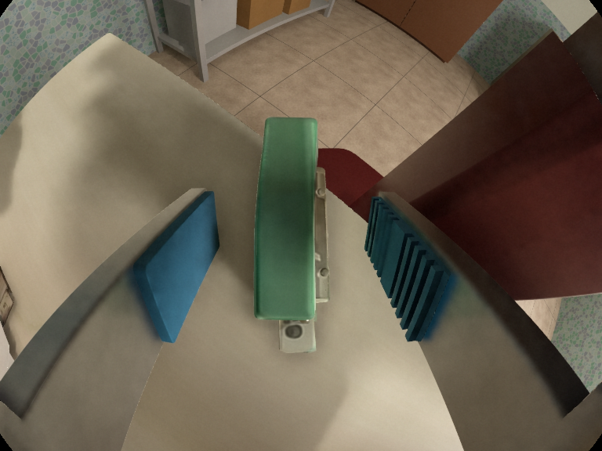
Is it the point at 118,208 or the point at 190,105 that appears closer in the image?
the point at 118,208

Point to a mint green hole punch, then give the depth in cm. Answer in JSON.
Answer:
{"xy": [287, 213], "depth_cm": 7.4}

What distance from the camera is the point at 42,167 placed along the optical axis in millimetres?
99

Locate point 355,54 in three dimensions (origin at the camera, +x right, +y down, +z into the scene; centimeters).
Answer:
(31.6, -99.2, 120.6)

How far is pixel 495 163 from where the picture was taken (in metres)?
0.098

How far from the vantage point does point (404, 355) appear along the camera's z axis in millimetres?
119

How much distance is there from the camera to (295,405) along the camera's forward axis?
102 mm

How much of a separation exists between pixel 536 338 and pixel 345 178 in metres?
0.611

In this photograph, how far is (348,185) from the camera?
2.001 feet

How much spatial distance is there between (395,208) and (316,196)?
5.0 cm

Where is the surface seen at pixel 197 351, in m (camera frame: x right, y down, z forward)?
(-0.048, 0.059, 0.100)

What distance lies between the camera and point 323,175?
0.118m

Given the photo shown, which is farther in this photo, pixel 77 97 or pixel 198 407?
pixel 77 97

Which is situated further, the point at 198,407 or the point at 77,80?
the point at 77,80

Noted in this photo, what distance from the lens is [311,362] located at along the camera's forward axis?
10.9cm

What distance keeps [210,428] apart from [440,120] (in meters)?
1.579

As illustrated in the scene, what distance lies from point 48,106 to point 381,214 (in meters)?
0.235

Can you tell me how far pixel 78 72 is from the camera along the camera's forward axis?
0.117 meters
